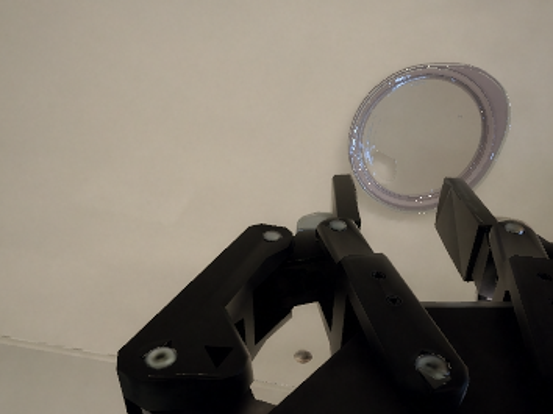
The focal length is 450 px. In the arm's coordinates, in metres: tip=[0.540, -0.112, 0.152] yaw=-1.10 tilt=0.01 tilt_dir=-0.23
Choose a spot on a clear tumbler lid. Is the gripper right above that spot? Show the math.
Clear tumbler lid: at (420, 105)
Where the gripper would land: (368, 143)
Offset right in the picture ≈ 0.025 m
Offset up in the picture ≈ 0.020 m
Picture right, in the arm's axes = (cos(yaw), sin(yaw)) = (cos(-1.10), sin(-1.10)) = (0.454, -0.891)
Picture up, in the arm's axes = (-sin(yaw), cos(yaw)) = (0.891, 0.454)
Move = offset right * picture right + offset up * picture up = 0.025 * (0.454, -0.891) + 0.020 * (0.891, 0.454) = (0.029, -0.013) m
Goal = tip + move = (0.540, -0.112) + (0.029, -0.013) = (0.569, -0.125) m
Length of the move = sqrt(0.029^2 + (-0.013)^2) = 0.032 m
Lined up (within 0.02 m)? 0.032 >= 0.02, so no
